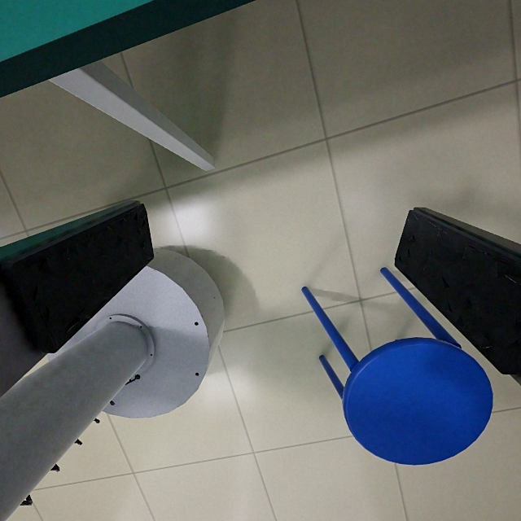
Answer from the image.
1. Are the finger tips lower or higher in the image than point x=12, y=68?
lower
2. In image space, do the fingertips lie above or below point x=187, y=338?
above
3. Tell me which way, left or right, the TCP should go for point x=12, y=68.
left
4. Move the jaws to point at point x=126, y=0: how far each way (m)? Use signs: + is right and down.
-0.094, -0.112
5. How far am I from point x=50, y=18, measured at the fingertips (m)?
0.213
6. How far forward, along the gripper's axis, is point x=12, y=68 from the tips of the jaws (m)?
0.118
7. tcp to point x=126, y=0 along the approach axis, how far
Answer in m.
0.116
